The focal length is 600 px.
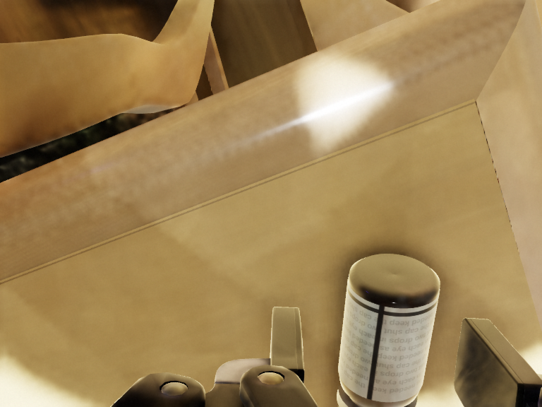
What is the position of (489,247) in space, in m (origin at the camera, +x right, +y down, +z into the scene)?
(0.066, 0.013, 0.180)

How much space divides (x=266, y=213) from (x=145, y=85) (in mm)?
228

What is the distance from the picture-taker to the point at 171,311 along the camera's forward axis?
191 mm

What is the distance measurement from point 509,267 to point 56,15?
0.878 m

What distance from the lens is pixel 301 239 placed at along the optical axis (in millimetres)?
180

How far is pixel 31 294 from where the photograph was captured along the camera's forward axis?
0.189m

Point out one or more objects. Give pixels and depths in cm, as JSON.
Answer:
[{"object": "small bottle", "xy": [377, 316], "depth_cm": 16.2}]

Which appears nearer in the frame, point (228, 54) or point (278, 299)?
point (278, 299)

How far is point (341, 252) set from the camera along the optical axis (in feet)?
0.594

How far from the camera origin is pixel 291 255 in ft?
0.597

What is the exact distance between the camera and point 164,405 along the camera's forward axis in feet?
0.346

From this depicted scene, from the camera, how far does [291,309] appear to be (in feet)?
0.517

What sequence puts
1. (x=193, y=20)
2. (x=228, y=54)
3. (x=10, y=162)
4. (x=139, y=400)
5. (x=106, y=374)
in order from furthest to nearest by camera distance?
(x=228, y=54), (x=193, y=20), (x=10, y=162), (x=106, y=374), (x=139, y=400)

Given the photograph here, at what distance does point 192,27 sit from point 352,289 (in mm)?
464

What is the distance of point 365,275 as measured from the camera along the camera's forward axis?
167 mm

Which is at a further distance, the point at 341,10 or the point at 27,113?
the point at 341,10

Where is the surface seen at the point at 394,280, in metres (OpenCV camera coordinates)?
(0.034, 0.021, 0.166)

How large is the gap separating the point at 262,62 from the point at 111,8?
24.2cm
